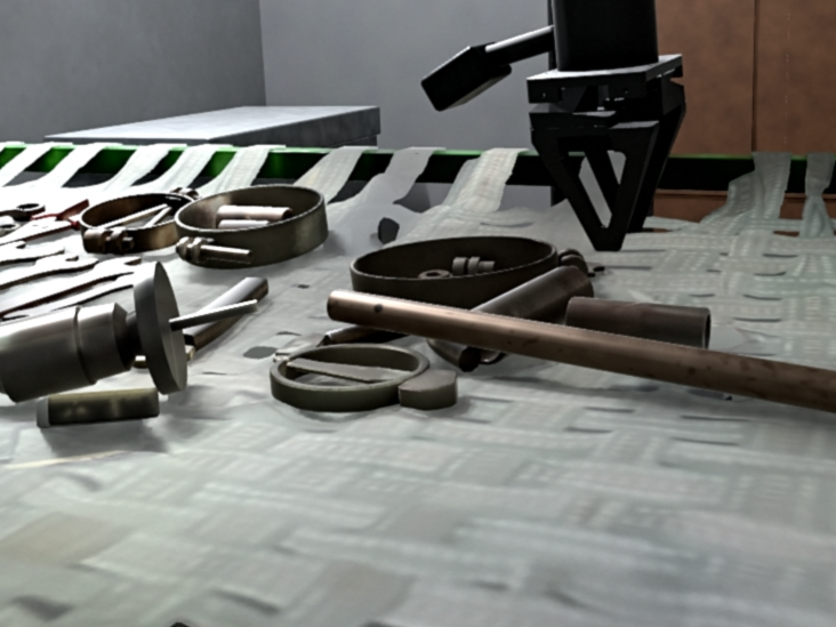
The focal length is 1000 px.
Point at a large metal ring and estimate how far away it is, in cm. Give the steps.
Position in the image: (225, 251)
Opposite edges: (177, 237), (326, 217)
Apparent span = √((326 − 177)² + (237 − 217)²) = 150 px
Physical span ≈ 12.7 cm
Distance = focal length × physical span / apparent span = 1000 × 12.7 / 150 = 84.7 cm
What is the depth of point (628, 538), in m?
0.354
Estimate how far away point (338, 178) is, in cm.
102.4
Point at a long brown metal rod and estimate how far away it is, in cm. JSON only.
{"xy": [515, 338], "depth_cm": 54.5}
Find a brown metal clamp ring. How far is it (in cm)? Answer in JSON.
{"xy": [104, 235], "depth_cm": 86.4}
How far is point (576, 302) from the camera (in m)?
0.605
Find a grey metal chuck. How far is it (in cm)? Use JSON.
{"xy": [73, 334], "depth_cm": 51.8}
